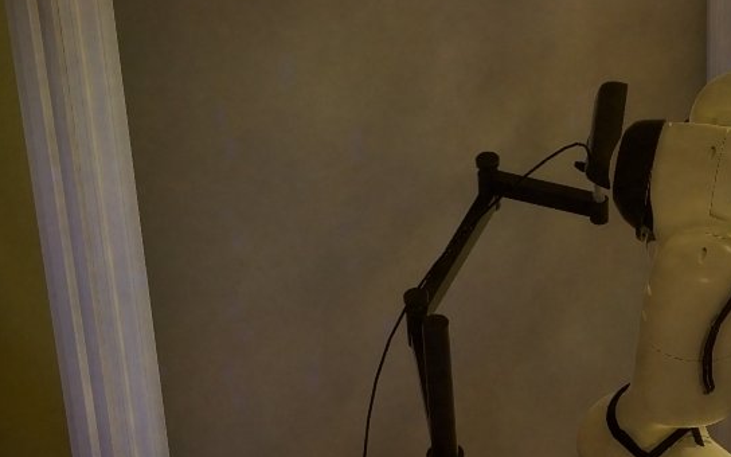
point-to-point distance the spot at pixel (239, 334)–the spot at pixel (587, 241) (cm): 60
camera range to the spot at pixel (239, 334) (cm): 435
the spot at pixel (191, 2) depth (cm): 402
